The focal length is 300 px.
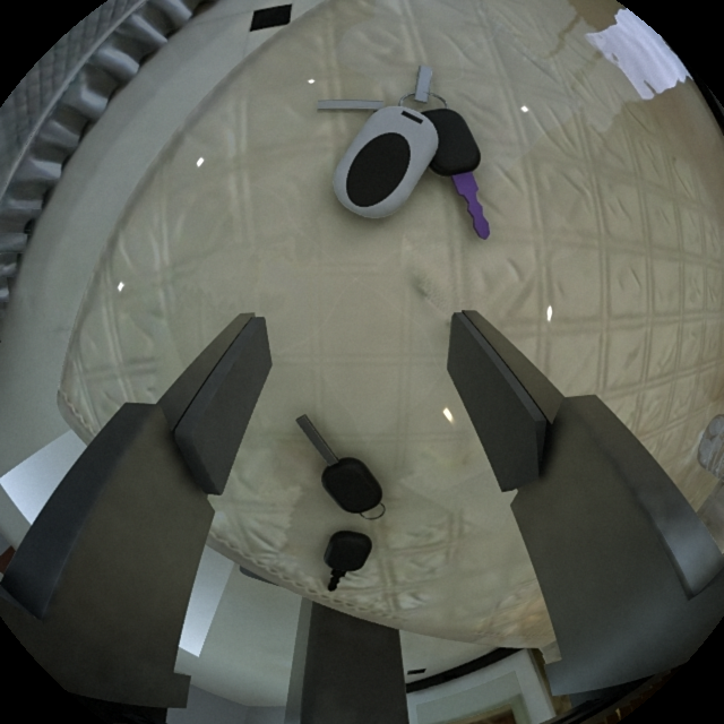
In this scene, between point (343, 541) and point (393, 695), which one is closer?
point (343, 541)

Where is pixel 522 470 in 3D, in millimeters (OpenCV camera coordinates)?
(24, 16, 39)

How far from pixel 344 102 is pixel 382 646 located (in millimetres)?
626

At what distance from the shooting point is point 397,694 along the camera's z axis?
0.252 meters

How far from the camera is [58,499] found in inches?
0.69

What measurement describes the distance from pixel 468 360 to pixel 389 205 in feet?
0.267

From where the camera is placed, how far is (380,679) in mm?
276

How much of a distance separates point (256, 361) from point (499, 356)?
50mm

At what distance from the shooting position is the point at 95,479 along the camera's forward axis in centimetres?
2.1

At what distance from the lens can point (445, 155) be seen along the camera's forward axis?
10.8cm

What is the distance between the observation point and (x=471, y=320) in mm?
67

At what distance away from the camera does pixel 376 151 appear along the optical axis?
10.4cm

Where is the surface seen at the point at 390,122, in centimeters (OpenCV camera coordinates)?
(1.2, -10.0, 10.0)

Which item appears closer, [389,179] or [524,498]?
[524,498]

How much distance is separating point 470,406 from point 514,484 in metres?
0.022

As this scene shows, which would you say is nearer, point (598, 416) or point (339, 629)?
point (598, 416)

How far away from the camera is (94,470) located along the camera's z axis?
22mm
